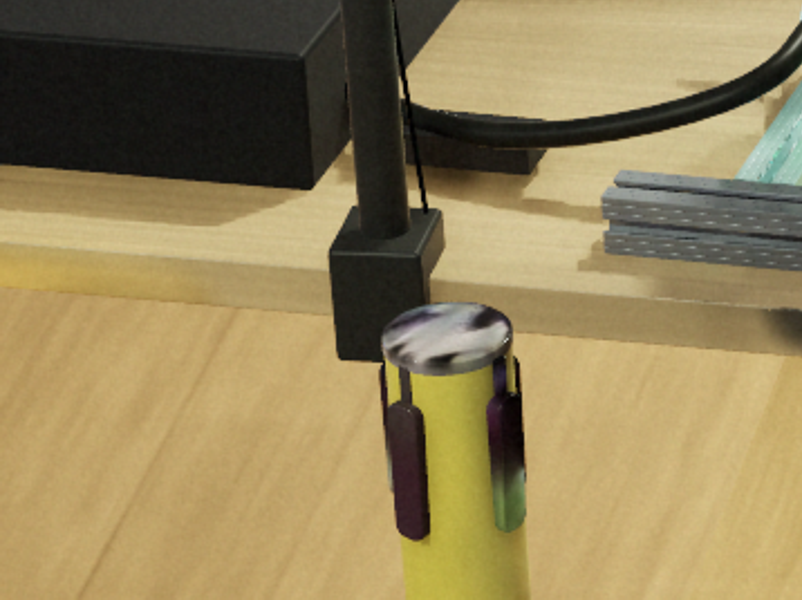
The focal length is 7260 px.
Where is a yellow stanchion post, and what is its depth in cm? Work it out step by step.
Position in the image: (467, 352)
Endpoints: (385, 456), (524, 448)
Apparent size = √((524 − 385)² + (456 − 448)²) = 139 px
Actual size ≈ 6.9 cm
Distance = focal length × actual size / apparent size = 7260 × 6.9 / 139 = 360.4 cm
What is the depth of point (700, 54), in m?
4.511
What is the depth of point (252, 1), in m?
4.385
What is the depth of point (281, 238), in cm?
428.8
